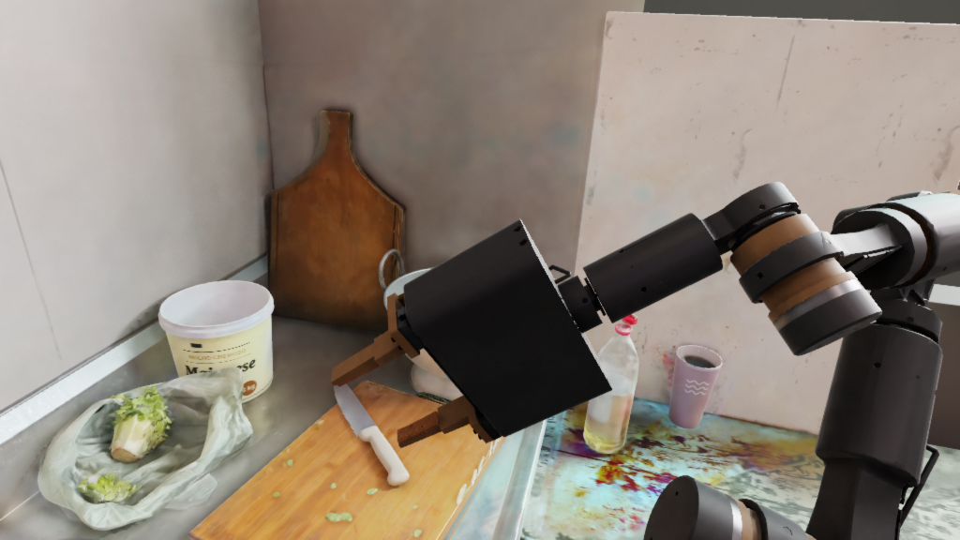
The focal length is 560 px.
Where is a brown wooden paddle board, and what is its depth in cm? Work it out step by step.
Pixel: (317, 280)
Edges: (327, 325), (341, 111)
Span in pixels = sqrt((341 - 327)^2 + (325 - 111)^2) = 214 px
Actual span: about 46.8 cm
Depth = focal length * actual span / span in pixels = 560 * 46.8 / 214 = 122.5 cm
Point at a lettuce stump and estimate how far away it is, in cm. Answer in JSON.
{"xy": [145, 424], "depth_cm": 86.5}
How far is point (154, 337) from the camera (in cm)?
98.4
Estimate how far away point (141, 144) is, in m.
0.914
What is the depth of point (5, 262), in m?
0.734
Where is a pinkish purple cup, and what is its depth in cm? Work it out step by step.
Pixel: (692, 364)
Edges: (674, 424), (703, 347)
Span in pixels = sqrt((703 - 674)^2 + (424 - 347)^2) = 82 px
Actual span: about 16.8 cm
Depth = focal length * actual span / span in pixels = 560 * 16.8 / 82 = 114.7 cm
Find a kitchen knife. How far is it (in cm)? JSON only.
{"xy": [358, 413], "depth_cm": 95.2}
